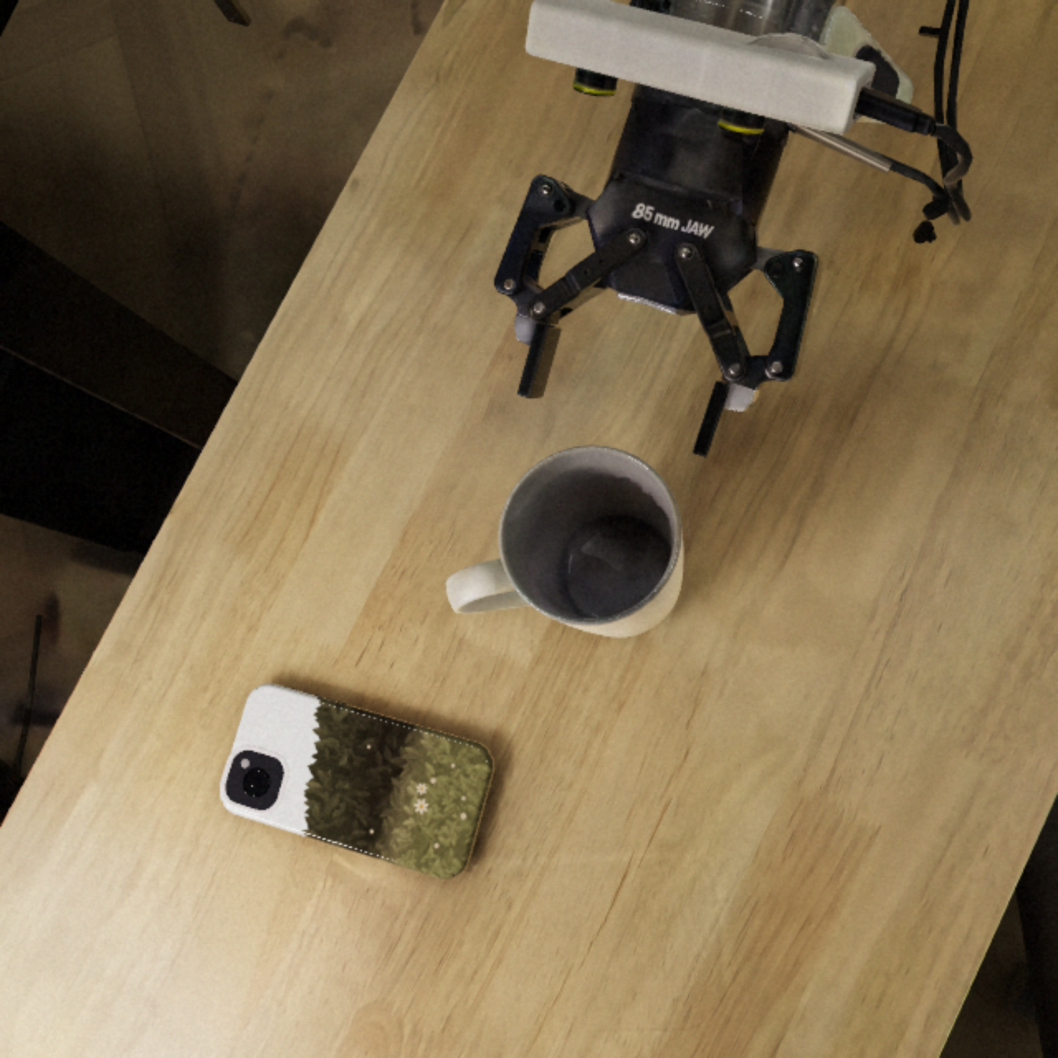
For my lab report, what is the width of the white mug?
1) 4.4 cm
2) 16.6 cm
3) 32.1 cm
4) 8.5 cm
-> 4
How far away does the white mug sit from the point where this was shot?
1) 133.9 cm
2) 265.7 cm
3) 67.5 cm
-> 3
